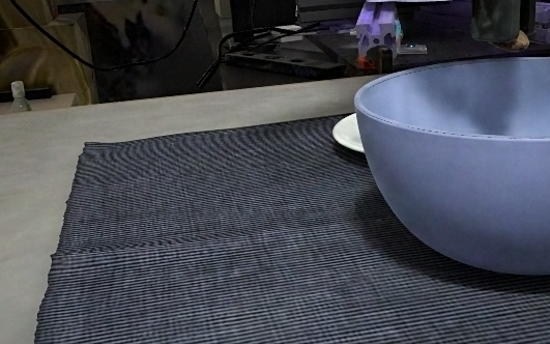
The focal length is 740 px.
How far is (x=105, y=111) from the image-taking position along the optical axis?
68.9 cm

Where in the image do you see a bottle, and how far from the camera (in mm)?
[16, 108], 1828 mm

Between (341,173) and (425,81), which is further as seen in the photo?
(341,173)

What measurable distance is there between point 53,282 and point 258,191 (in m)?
0.140

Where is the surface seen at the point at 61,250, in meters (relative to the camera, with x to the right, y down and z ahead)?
(-0.109, 0.040, 0.381)

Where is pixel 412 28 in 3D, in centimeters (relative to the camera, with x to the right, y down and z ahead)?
(20.0, -20.8, 107.6)

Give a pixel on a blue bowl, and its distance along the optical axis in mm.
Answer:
(528, 195), 262 mm

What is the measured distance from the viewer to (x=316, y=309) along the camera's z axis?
303mm

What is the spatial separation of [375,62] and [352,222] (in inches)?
17.47

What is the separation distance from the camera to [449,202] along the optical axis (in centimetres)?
28.0

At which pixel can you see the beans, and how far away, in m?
(518, 45), 0.340 m

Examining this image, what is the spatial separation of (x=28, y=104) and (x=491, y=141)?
1732mm

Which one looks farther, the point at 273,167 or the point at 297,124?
the point at 297,124

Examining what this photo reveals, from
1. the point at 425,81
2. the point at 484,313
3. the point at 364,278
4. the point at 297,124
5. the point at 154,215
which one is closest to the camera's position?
the point at 484,313

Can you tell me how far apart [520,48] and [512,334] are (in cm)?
13.7

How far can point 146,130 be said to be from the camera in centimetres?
61.2

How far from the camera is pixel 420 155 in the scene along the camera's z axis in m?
0.279

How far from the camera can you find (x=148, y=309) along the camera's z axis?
315 millimetres

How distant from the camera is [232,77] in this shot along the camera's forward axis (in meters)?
0.904

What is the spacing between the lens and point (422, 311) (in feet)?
0.967
